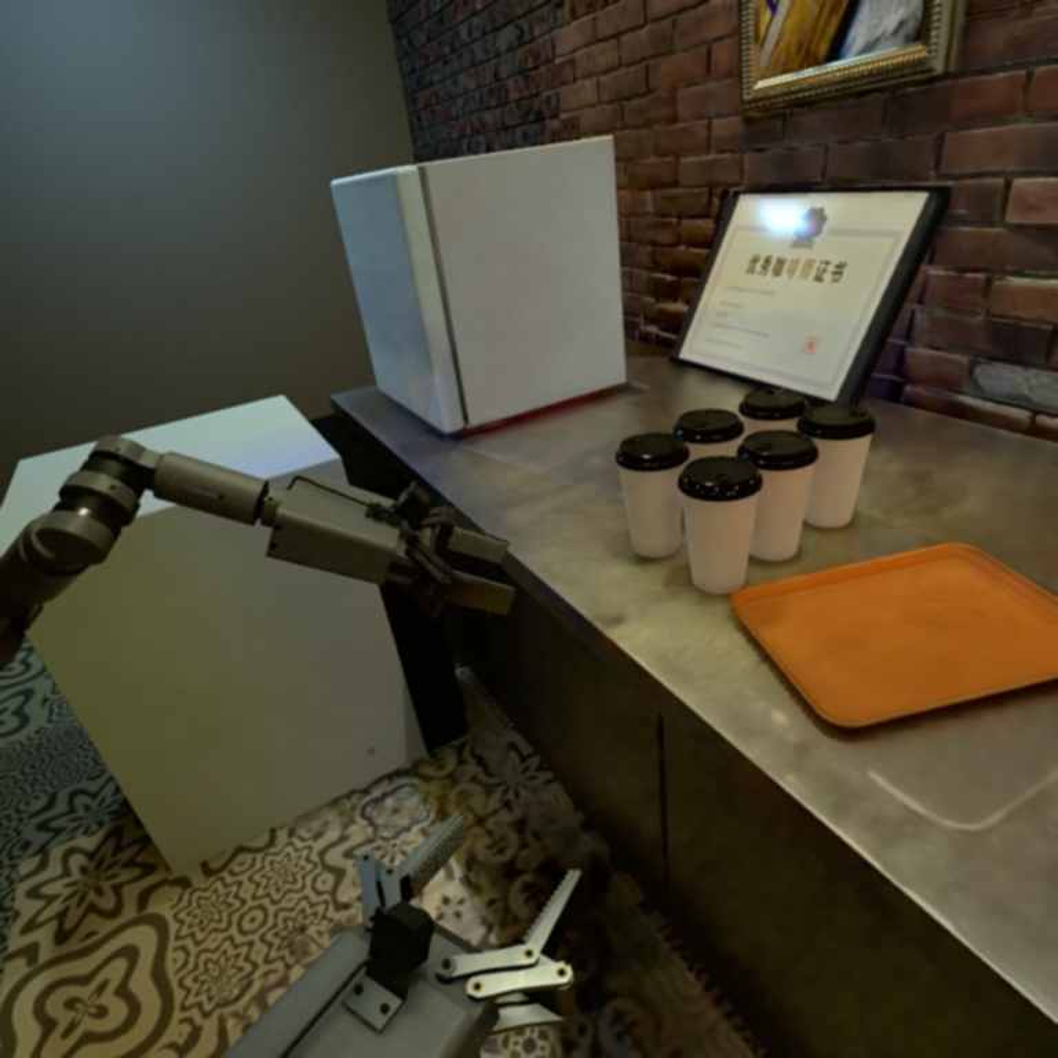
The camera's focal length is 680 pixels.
Comparing how far the white appliance and the orange tray are from the camera, the nearer is the orange tray.
Width-wise, the white appliance comes in at 0.584 meters.
Comparing how far the white cup at pixel (x=728, y=529) and the framed certificate are from the camera, the farther is the framed certificate.
